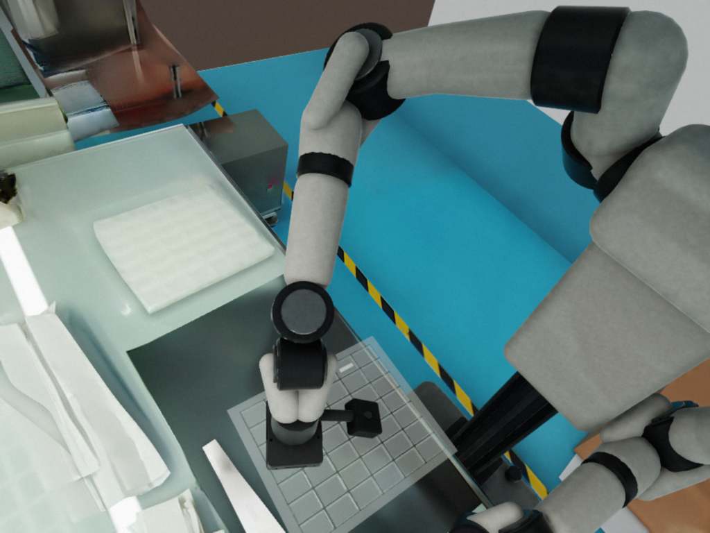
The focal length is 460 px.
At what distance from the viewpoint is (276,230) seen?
6.532 feet

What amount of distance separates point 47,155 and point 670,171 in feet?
4.14

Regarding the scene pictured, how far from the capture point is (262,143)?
5.350 ft

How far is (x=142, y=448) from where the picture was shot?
2.107ft

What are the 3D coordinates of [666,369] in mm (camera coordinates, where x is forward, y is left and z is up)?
(524, -353, -116)

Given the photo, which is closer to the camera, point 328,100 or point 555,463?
point 328,100

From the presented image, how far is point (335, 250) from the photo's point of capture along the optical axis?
0.50 metres

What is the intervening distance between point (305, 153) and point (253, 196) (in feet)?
4.23

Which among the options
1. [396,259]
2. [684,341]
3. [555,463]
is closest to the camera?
[684,341]

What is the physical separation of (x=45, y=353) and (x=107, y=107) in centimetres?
83.0

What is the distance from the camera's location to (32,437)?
63.2 centimetres

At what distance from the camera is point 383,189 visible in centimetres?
228.9

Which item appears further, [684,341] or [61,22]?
[61,22]

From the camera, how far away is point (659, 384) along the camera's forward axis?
54.5 cm

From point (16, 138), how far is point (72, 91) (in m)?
0.20

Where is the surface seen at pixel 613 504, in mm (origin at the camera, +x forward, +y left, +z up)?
(542, -302, -278)

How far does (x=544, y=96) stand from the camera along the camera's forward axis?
42.9 centimetres

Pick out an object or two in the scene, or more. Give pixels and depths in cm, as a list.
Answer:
- long white strip (238, 497): 63.0 cm
